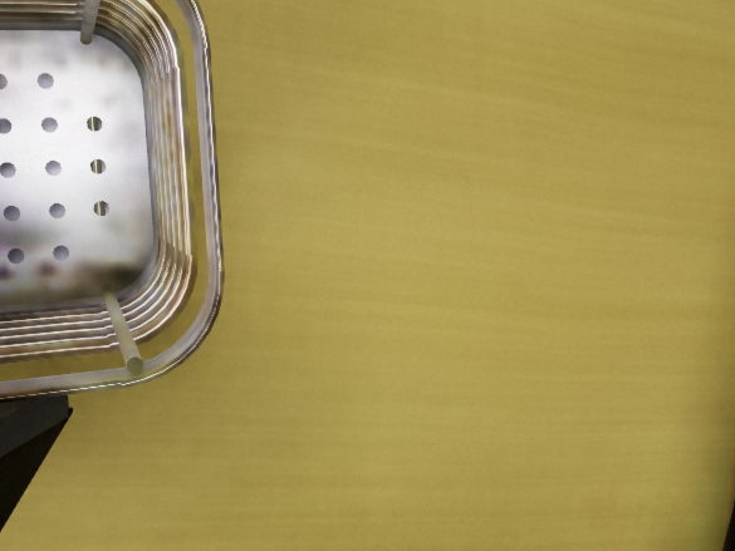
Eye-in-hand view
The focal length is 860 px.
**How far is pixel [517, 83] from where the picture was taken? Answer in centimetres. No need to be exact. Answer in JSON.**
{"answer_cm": 32}

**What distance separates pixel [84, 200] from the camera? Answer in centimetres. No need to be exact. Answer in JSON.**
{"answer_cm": 23}

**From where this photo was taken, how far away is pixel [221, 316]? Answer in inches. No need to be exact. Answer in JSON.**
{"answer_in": 11}

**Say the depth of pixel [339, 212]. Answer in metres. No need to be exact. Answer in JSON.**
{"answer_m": 0.30}

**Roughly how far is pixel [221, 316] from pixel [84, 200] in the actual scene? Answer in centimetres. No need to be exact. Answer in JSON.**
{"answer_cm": 7}

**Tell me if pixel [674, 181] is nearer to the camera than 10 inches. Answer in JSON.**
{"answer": false}

